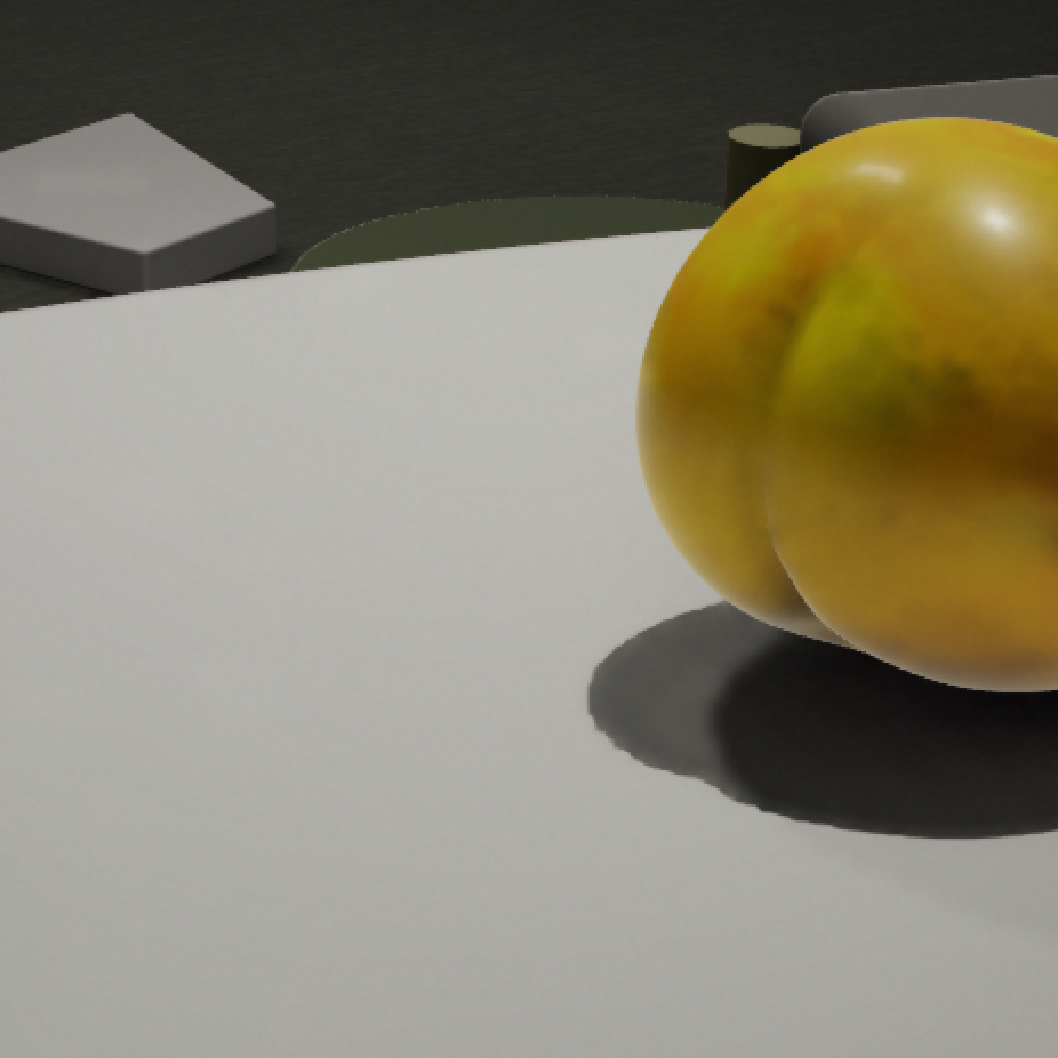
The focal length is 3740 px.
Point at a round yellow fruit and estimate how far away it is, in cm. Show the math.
Position in the image: (970, 353)
Endpoints: (898, 121), (898, 666)
Size in pixels = 666 - 121 = 545 px
Physical size ~ 5.2 cm
Distance from the camera = focal length * physical size / size in pixels = 3740 * 5.2 / 545 = 35.7 cm
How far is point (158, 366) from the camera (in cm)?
47.4
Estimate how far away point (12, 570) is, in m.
0.407
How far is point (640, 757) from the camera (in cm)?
35.7
